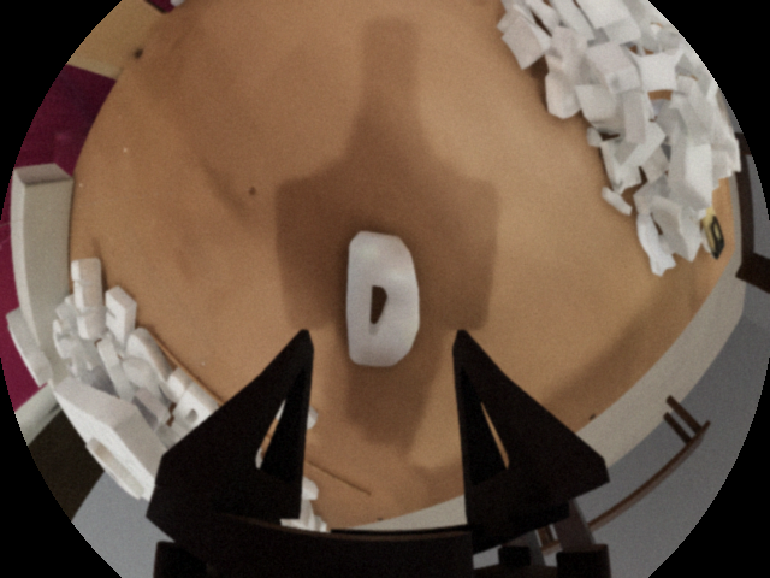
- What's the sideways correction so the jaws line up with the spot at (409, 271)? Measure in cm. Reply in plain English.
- The sideways correction needed to align the end effector with the spot at (409, 271) is 1.2 cm right.
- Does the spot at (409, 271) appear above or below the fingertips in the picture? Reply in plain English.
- The spot at (409, 271) appears above the fingertips in the picture.
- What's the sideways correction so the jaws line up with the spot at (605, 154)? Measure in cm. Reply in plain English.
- The sideways correction needed to align the end effector with the spot at (605, 154) is 12.6 cm right.
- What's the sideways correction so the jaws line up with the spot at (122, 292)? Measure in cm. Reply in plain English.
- The sideways correction needed to align the end effector with the spot at (122, 292) is 20.4 cm left.
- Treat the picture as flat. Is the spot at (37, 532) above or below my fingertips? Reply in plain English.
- The spot at (37, 532) appears below the fingertips in the picture.
